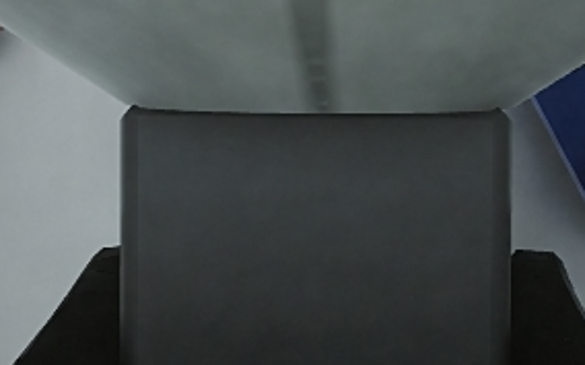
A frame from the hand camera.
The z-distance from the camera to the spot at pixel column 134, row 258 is 11.3 cm.
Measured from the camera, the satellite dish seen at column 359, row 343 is 11.2 cm away.
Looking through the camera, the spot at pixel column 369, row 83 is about 9.9 cm away.
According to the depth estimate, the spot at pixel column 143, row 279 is 11.3 cm from the camera.
